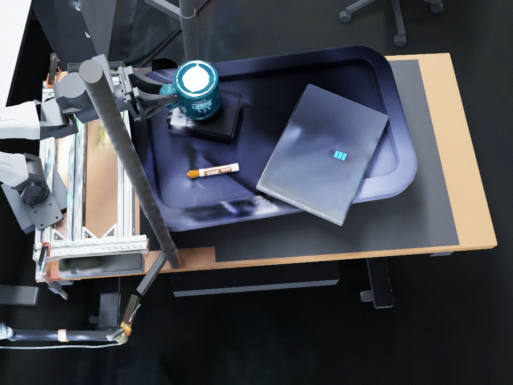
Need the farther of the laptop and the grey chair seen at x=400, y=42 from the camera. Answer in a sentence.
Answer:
The farther one is the grey chair.
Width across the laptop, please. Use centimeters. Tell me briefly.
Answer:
The laptop: about 21 cm.
